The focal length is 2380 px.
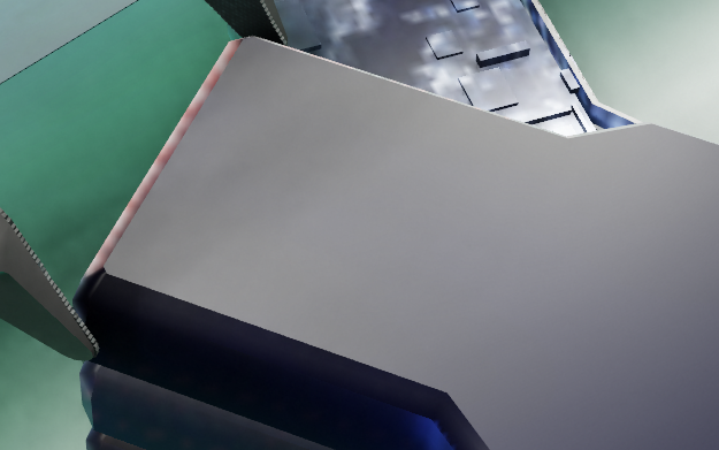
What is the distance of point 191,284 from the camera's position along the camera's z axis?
0.451 meters

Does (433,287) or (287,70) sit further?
(287,70)

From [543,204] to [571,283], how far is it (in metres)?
0.020

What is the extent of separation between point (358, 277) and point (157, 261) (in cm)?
3.9

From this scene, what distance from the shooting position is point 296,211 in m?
0.463

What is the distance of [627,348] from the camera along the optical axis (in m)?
0.445

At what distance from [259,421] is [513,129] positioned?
7.9cm

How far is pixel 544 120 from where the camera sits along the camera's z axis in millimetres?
648

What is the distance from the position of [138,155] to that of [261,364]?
0.740ft

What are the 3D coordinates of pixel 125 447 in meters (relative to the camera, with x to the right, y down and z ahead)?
(-0.048, 0.046, 0.489)

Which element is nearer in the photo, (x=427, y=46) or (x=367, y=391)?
(x=367, y=391)

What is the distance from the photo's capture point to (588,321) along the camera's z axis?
0.449m

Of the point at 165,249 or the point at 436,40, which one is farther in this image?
the point at 436,40

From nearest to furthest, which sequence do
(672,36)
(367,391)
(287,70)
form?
(367,391) → (287,70) → (672,36)

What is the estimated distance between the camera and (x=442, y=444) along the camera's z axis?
17.19 inches

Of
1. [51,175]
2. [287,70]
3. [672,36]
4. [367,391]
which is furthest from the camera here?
[672,36]

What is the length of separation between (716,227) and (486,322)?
0.171 feet

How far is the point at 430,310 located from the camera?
44.9 centimetres

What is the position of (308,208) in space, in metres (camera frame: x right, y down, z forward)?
(-0.010, -0.003, 0.464)

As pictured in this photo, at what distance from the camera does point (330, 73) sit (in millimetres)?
487

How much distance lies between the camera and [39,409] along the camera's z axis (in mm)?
607

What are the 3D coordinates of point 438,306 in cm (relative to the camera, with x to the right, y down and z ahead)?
(1.5, 1.5, 45.0)

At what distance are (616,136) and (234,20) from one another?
0.085m
